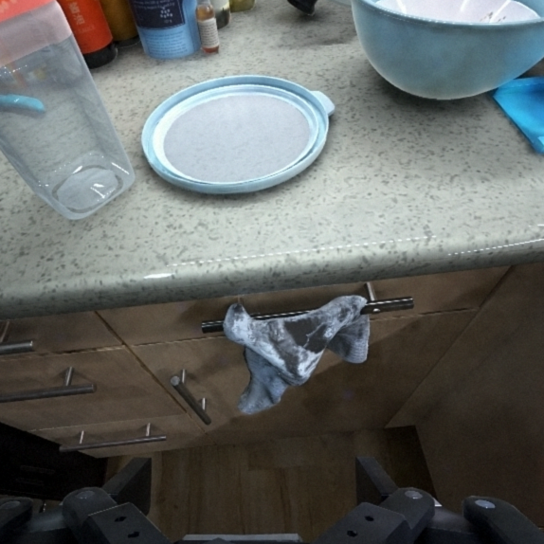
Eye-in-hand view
camera-to-spot at pixel (312, 22) distance (centimeters) = 53.3
depth of the small spice bottle at (212, 43) (centimeters) = 48.2
camera range to the drawer at (127, 396) (centimeters) = 56.2
true distance the grey towel at (281, 351) to the small spice bottle at (212, 43) (centimeters) = 41.7
depth of the grey towel at (281, 351) (centimeters) = 30.2
the round lid at (272, 132) or the spot at pixel (39, 409) farther away = spot at pixel (39, 409)
dist the drawer at (127, 396) to the round lid at (272, 132) (centimeters) = 44.7
